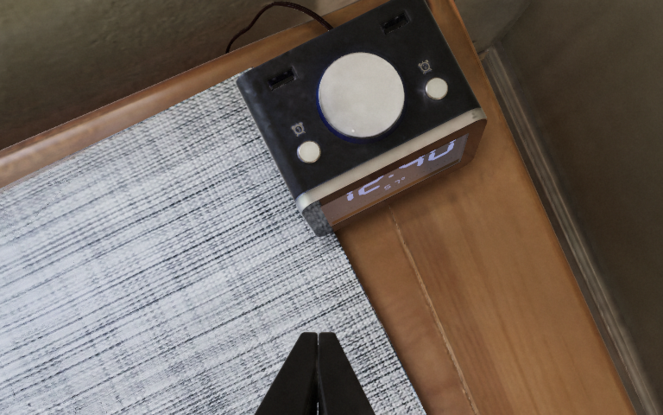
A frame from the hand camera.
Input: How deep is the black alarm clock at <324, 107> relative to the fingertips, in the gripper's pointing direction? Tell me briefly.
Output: Close to 13.0 cm.
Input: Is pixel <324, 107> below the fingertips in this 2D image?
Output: No.
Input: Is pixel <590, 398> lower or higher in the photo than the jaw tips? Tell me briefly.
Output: In the photo, pixel <590, 398> appears lower than the jaw tips.
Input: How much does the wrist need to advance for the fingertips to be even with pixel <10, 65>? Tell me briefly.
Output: Estimated 27.2 cm.
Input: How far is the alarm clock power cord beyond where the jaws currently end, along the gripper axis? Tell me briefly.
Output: 26.4 cm ahead.
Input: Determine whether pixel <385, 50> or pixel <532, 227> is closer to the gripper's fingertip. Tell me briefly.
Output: pixel <385, 50>
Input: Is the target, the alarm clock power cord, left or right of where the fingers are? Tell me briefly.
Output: Confirmed: left.
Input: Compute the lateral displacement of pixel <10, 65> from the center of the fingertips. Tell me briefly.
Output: Estimate: 22.3 cm to the left.
